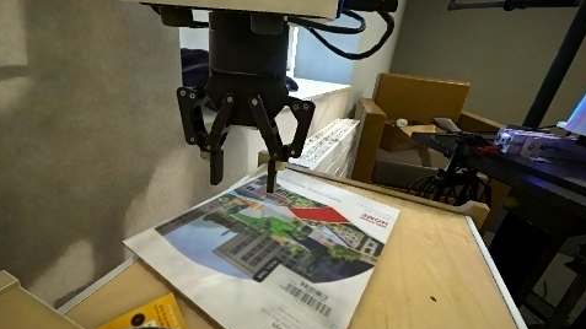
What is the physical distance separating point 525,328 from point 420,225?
144 mm

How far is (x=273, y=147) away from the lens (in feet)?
0.83

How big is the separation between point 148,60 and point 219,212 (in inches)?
8.35

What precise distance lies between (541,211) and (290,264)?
513mm

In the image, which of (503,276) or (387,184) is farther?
(387,184)

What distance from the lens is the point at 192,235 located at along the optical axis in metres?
0.27

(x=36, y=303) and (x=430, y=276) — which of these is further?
(x=430, y=276)

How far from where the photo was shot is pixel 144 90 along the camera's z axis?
316 mm

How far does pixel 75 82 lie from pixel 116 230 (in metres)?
0.19

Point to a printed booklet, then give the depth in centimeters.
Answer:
[293, 269], 24.3 centimeters

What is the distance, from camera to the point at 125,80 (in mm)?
292

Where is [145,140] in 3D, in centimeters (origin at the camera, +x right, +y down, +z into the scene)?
(-20.1, -3.2, 33.5)

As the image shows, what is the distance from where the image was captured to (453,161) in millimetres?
547

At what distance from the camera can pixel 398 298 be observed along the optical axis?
231mm

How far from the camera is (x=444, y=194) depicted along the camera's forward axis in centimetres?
134.3

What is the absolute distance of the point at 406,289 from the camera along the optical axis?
0.24m

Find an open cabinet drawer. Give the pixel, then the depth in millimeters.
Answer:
(440, 259), 288 millimeters

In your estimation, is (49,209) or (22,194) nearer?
(22,194)

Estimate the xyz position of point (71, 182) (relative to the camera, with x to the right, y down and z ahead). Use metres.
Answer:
(-0.240, 0.020, 0.265)
